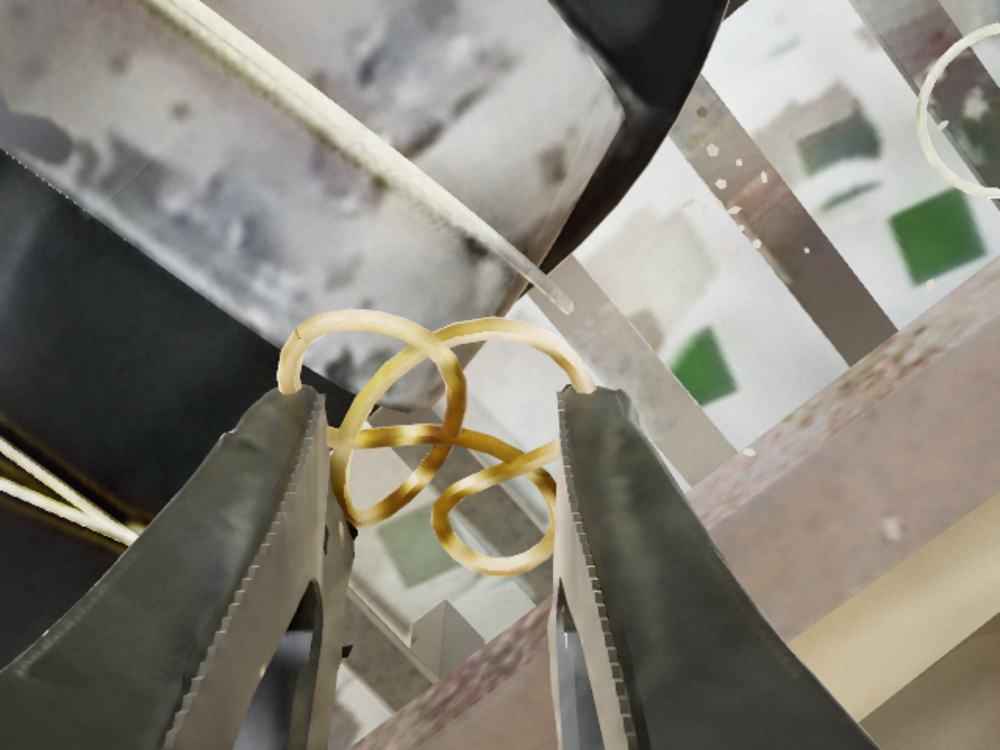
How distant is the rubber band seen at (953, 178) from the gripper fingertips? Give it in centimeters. About 11.0 cm
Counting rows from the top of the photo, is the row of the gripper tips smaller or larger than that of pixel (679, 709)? Smaller
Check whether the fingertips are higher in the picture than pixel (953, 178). No
